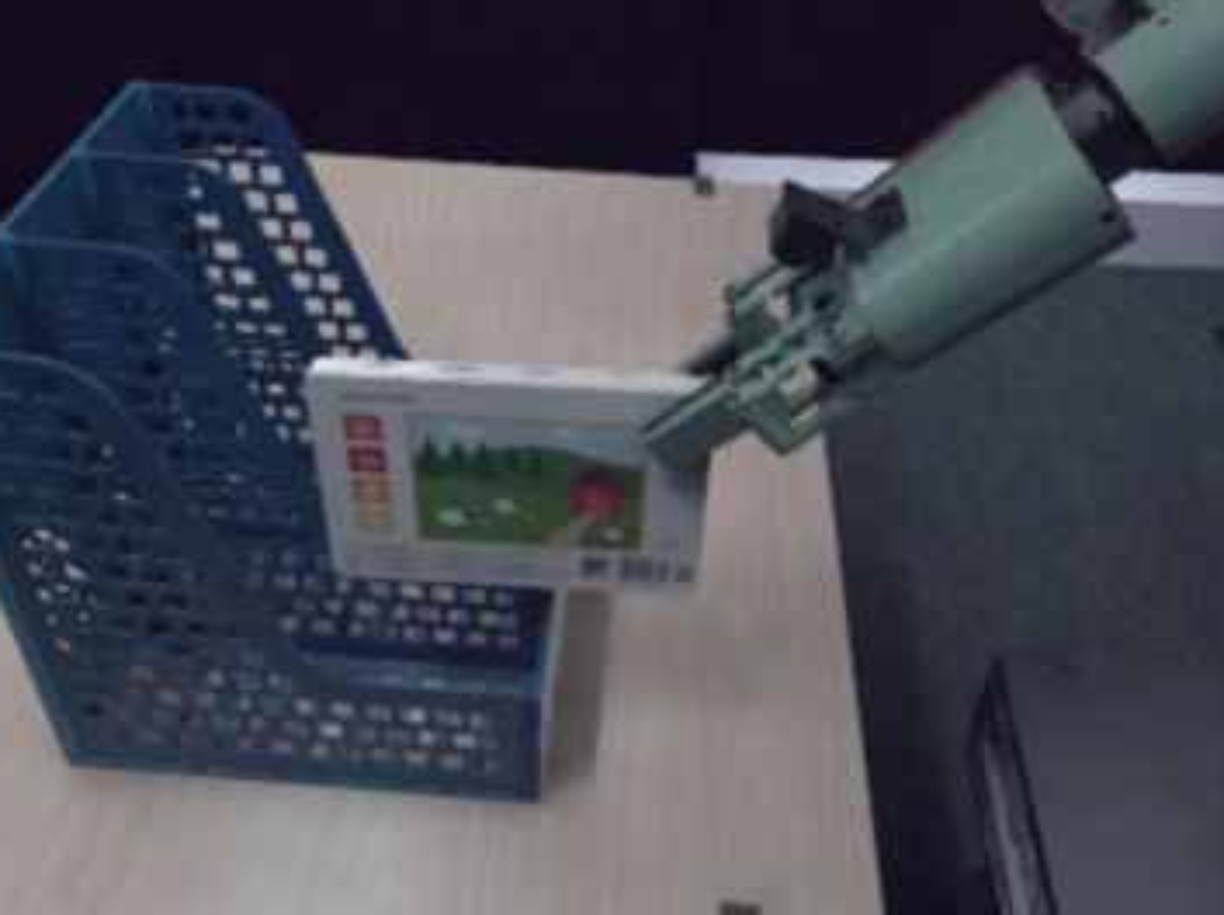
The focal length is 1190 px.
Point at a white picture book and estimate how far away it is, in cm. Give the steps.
Location: (476, 507)
Endpoints: (315, 463), (707, 485)
Apparent size = sqrt((707 - 315)**2 + (485 - 463)**2) = 393 px
Actual size ~ 17.9 cm
Depth = focal length * actual size / apparent size = 1190 * 17.9 / 393 = 54.2 cm
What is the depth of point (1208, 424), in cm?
196.6
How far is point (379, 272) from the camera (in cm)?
103.3
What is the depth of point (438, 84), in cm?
215.7
